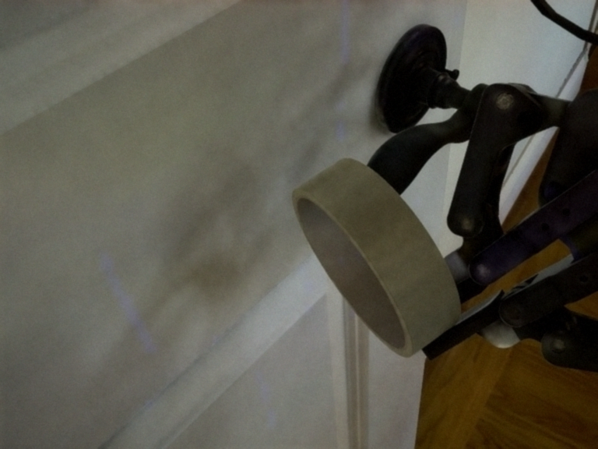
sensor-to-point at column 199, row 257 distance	300 millimetres
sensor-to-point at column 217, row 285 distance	321 millimetres
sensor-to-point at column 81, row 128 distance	217 millimetres
